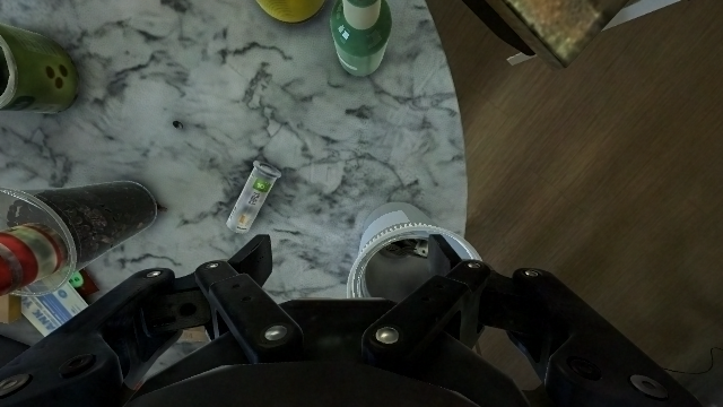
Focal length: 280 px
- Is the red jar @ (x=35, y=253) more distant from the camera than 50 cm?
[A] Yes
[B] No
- B
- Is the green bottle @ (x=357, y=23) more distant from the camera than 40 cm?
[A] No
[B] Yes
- A
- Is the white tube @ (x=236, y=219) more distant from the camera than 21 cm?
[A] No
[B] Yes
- B
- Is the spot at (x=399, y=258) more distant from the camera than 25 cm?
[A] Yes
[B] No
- A
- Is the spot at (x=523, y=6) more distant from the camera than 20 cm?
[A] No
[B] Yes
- B
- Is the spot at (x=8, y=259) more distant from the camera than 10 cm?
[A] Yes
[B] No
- A
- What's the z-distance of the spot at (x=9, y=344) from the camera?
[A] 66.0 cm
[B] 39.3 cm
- B
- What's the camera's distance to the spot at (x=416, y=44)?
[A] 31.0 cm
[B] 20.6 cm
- A
